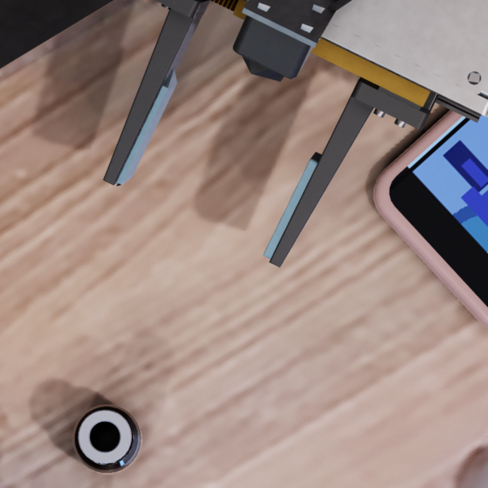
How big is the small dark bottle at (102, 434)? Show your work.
Physical span ≈ 2.7 cm
Opposite edges: (82, 414), (132, 464)
Span in pixels = sqrt((132 - 82)^2 + (464 - 414)^2) = 71 px
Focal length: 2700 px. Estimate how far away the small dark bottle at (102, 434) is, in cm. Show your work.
Distance from the camera = focal length * physical span / span in pixels = 2700 * 2.7 / 71 = 102.7 cm
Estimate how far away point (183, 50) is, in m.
0.96
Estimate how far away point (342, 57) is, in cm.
93.3
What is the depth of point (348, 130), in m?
0.94
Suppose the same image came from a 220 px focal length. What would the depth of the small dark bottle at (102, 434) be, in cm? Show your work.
Distance from the camera = focal length * physical span / span in pixels = 220 * 2.7 / 71 = 8.4 cm
